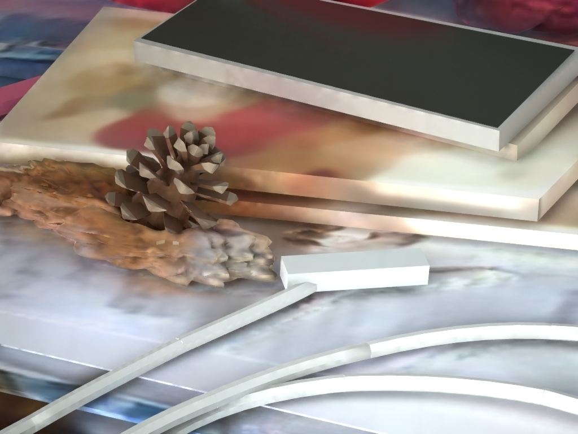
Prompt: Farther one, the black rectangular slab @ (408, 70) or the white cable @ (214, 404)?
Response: The black rectangular slab lies farther out.

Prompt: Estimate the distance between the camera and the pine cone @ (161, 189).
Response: Somewhere near 62 cm.

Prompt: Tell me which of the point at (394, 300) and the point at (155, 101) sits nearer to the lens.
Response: The point at (394, 300) sits closer.

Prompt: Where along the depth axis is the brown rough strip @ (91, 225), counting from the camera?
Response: About 61 cm.

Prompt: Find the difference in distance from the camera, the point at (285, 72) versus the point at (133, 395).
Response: Just about 14 cm.

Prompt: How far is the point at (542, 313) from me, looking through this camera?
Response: The point at (542, 313) sits about 60 cm away.

